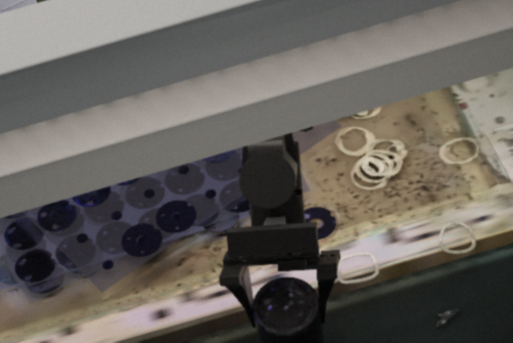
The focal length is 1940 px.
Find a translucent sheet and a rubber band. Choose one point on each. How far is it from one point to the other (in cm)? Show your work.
Translucent sheet: at (25, 243), depth: about 229.1 cm
Rubber band: at (440, 149), depth: about 231.0 cm
Offset in the image plane: about 50.5 cm
Depth offset = 231.0 - 229.1 = 1.9 cm
Straight-line distance = sqrt(offset in the image plane^2 + depth offset^2) = sqrt(50.5^2 + 1.9^2) = 50.5 cm
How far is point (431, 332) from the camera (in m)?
2.176
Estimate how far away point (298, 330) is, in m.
2.065
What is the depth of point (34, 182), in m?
0.905
